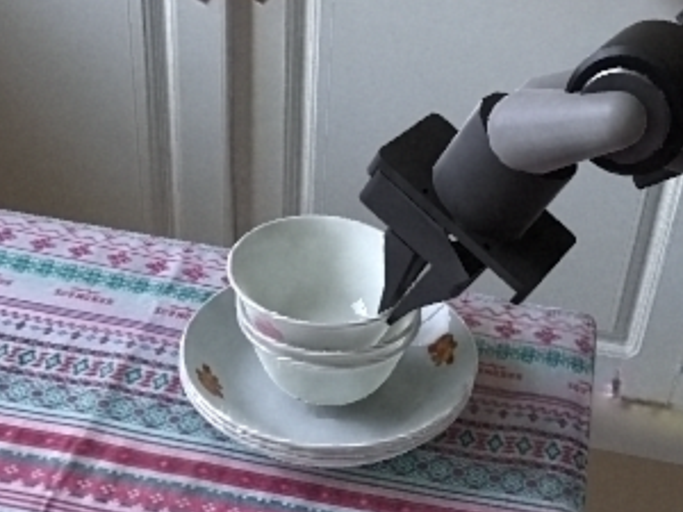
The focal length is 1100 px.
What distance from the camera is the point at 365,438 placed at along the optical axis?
639 millimetres

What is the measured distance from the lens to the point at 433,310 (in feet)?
2.329

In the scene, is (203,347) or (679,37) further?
(203,347)

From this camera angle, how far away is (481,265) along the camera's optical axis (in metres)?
0.552

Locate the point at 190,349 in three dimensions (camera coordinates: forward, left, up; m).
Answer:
(0.663, 0.089, -0.056)

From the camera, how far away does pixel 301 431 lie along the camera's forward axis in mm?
643

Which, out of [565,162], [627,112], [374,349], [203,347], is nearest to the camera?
[627,112]

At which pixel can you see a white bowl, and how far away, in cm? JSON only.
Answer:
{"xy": [338, 387], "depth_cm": 62.8}

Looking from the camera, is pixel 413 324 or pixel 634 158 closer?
pixel 634 158

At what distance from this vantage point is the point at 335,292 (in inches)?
26.88

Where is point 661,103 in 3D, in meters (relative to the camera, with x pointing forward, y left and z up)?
(0.455, -0.133, 0.064)

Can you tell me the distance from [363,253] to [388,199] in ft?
0.426

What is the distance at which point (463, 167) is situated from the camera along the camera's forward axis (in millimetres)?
524

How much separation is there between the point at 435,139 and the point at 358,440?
184 millimetres

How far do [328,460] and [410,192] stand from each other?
0.522 ft

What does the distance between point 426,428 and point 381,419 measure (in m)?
0.052

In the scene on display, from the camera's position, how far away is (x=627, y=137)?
45.7cm

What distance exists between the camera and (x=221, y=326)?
2.288 feet
